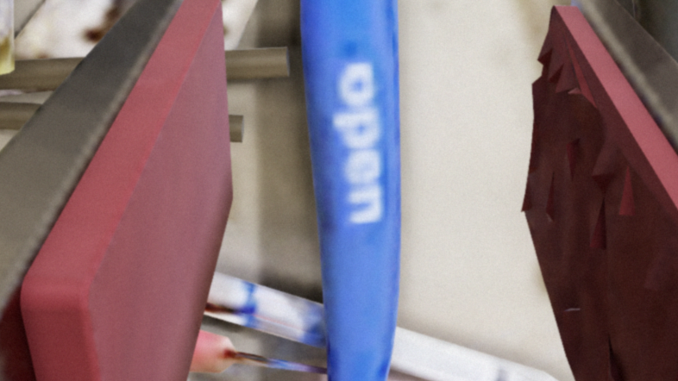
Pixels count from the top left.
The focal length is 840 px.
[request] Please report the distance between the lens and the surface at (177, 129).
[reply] approximately 57 millimetres
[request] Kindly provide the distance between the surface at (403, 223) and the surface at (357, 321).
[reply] approximately 18 millimetres
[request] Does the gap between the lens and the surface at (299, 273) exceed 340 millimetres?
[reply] nope
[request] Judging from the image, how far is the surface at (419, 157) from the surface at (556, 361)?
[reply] approximately 49 millimetres
